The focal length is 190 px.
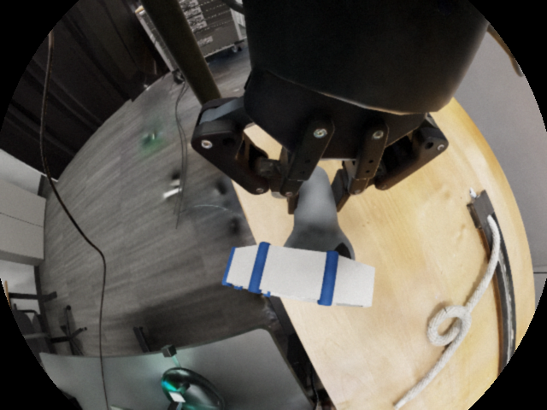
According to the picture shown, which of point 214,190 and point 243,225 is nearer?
point 243,225

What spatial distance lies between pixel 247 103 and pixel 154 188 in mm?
1380

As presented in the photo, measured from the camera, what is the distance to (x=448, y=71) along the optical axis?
23 mm

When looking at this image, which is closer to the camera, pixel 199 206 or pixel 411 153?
pixel 411 153

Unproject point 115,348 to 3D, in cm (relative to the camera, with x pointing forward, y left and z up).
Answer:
(86.8, 123.9, -112.5)

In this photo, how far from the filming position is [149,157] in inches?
49.73

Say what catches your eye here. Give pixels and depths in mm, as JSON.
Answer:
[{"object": "long black channel bar", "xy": [479, 203], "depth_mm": 212}, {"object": "grey rope", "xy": [449, 312], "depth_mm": 167}, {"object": "white angular gadget", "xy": [320, 243], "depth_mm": 120}]

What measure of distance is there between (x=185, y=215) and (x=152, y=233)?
277 millimetres

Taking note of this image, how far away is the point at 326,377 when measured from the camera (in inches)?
7.69

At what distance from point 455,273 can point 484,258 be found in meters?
0.097

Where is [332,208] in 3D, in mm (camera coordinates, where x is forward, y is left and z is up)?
(142, -44, -3)

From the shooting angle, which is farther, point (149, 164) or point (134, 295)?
point (149, 164)

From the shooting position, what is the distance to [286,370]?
0.197 meters

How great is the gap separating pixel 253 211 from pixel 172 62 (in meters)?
1.848

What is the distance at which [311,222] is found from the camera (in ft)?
0.430

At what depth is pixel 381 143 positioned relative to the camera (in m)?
0.073

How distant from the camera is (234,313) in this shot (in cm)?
90.5

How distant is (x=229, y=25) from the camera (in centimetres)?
115.1
